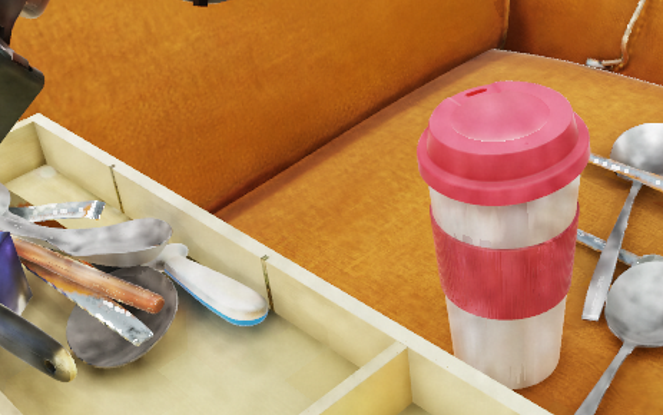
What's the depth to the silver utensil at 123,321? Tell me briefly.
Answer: Approximately 0.484 meters.
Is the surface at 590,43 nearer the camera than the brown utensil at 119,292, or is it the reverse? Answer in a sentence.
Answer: Pretty sure it's the brown utensil at 119,292.
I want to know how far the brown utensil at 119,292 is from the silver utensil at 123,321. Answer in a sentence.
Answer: The distance is about 0.018 meters.
